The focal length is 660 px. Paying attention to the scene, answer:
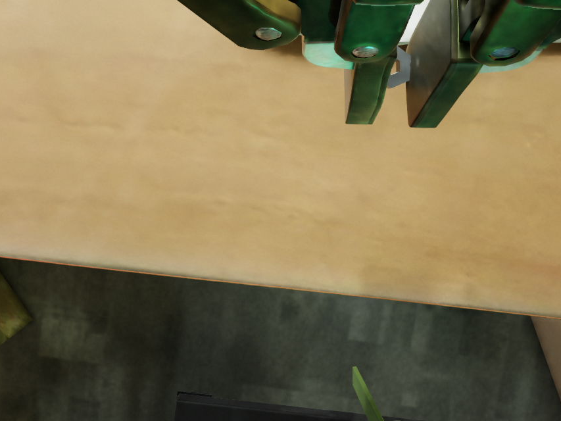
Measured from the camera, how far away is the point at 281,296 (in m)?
1.09

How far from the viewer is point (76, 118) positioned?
0.22 meters

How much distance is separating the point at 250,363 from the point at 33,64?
933 millimetres

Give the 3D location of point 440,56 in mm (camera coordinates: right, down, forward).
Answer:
(34, -33, 141)

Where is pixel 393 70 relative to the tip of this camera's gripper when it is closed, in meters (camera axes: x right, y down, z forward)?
(0.011, -0.017, 0.057)

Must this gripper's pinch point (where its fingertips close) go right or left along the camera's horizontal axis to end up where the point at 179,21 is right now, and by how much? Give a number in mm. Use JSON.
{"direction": "left", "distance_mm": 62}

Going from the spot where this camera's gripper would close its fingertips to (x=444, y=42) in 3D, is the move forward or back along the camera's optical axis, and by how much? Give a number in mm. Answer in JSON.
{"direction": "back", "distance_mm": 31}

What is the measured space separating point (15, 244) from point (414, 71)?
0.15 metres

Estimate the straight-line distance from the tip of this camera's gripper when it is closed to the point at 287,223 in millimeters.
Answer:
74

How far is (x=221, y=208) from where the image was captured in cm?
22.7

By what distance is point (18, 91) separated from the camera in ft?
0.72

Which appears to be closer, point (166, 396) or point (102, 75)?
point (102, 75)

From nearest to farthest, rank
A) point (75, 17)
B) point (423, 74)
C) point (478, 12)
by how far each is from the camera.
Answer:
point (478, 12) → point (423, 74) → point (75, 17)

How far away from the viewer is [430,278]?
23.3cm

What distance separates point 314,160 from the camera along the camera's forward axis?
22.8cm

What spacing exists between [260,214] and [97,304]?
91.8 centimetres

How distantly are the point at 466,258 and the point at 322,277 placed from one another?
0.05 metres

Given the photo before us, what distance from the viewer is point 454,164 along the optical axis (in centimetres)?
23.0

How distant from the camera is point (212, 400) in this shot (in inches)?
39.55

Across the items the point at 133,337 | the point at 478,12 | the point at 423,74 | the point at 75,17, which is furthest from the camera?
the point at 133,337

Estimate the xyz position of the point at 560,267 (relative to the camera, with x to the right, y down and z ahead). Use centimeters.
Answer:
(9.8, 2.0, 23.5)

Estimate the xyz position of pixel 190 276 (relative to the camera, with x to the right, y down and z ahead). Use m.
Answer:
(-0.031, 0.023, 0.229)

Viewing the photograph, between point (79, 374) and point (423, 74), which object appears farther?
point (79, 374)

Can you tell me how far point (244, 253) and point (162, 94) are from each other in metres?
0.06

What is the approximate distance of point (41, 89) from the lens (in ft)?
0.73

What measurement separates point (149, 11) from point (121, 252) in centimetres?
8.3

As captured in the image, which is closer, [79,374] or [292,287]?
[292,287]
